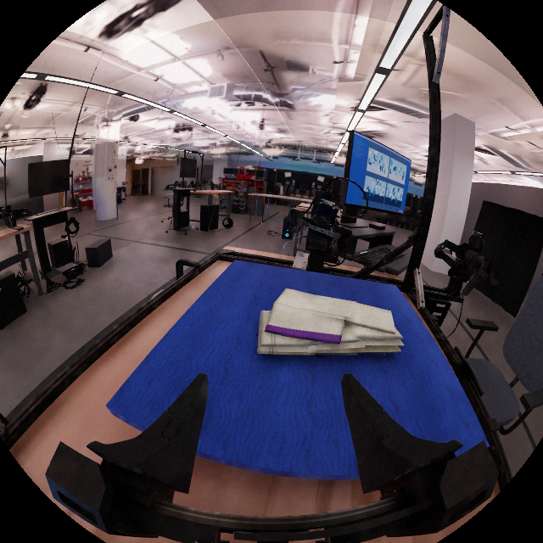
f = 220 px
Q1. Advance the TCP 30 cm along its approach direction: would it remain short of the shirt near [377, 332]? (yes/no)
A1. no

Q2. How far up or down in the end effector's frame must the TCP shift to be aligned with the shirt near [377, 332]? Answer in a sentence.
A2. The TCP, moving up or down in the gripper's frame to center on the shirt near [377, 332], needs to go 9.4 cm down.

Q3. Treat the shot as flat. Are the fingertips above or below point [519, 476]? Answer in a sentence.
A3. The fingertips appear above point [519, 476] in the shot.

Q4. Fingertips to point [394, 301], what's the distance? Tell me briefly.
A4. Distance from the fingertips to point [394, 301]: 44.9 cm.

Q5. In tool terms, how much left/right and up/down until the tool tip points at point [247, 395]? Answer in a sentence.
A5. Pointing the fingers straight at point [247, 395] calls for a shift of 2.8 cm to the left and 10.8 cm down.

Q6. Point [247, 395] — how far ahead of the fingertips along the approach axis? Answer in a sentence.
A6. The forward distance from the fingertips along the gripper's axis to point [247, 395] is 5.9 cm.

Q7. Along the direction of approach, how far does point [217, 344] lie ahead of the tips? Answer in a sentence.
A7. The forward offset of point [217, 344] from the gripper's fingertips along the tool axis is 14.0 cm.

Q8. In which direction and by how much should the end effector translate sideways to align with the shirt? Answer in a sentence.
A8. Measured left/right from the fingertips, the shirt sits 15.7 cm to the right.

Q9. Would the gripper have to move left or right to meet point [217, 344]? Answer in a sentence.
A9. With the gripper as reference, point [217, 344] sits to the left.

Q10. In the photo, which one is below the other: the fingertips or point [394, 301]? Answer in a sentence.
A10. The fingertips appear below point [394, 301] in the photo.

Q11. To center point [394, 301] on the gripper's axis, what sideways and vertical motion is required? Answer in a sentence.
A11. Aligning the claw with point [394, 301] in the gripper's frame takes 29.2 cm to the right and 14.8 cm down.

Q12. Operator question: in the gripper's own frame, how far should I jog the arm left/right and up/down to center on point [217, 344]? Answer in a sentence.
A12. To center point [217, 344] on the tool axis, the gripper moves 7.6 cm to the left and 10.6 cm down.

